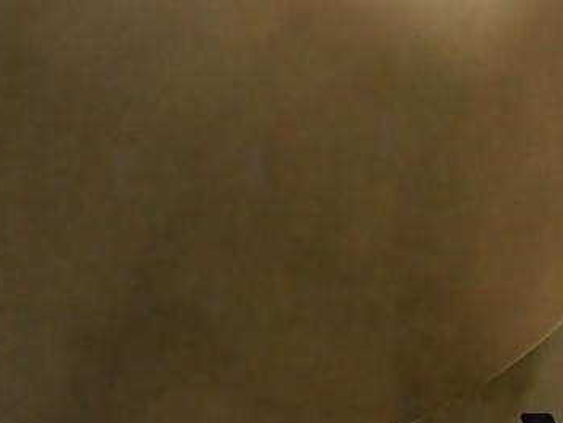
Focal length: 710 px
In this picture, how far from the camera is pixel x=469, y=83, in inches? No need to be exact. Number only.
4
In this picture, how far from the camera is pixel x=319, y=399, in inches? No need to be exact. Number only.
5
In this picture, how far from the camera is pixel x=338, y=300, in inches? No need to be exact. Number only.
4
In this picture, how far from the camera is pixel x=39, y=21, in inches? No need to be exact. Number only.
4
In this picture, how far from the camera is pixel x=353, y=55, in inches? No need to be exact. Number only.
4
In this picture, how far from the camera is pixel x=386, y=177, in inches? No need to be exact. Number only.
4
